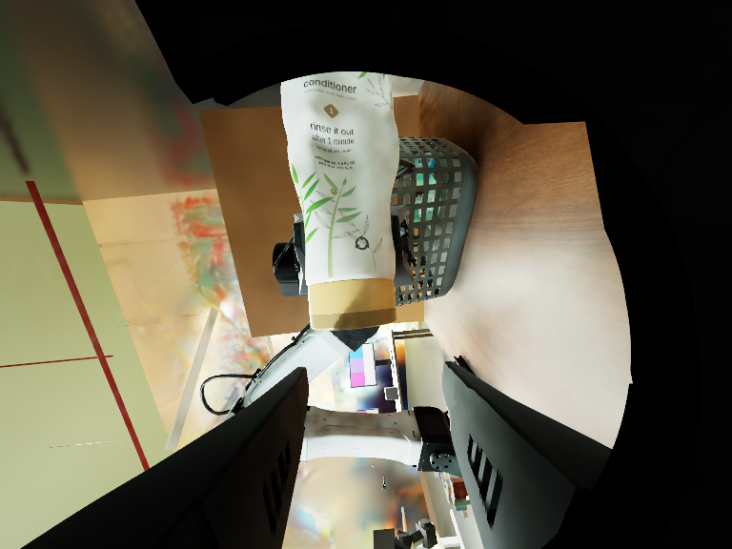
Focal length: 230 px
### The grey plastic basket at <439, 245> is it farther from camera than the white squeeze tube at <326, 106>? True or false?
True

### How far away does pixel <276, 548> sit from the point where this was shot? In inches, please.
2.5 inches

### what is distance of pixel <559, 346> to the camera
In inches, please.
11.0 inches

